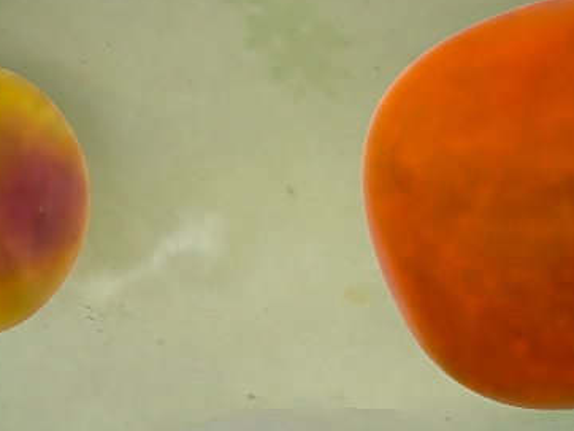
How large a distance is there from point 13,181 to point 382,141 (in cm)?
8.6

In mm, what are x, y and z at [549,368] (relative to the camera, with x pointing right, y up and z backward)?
(40, -23, -160)

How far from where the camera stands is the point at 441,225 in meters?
0.159

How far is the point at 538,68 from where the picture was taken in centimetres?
16.1

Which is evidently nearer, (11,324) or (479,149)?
(479,149)

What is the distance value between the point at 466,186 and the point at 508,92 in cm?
1.7

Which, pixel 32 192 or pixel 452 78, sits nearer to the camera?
pixel 452 78

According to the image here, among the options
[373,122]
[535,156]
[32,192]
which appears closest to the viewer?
[535,156]

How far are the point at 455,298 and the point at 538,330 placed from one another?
13 mm

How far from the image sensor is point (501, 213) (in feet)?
0.503

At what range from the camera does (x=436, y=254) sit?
16.0cm

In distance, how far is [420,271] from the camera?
164 mm

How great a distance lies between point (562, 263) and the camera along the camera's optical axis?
150 mm

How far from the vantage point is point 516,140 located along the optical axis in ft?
0.509

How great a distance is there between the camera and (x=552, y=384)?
0.163 metres

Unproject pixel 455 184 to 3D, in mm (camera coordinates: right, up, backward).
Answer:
(26, 5, -158)
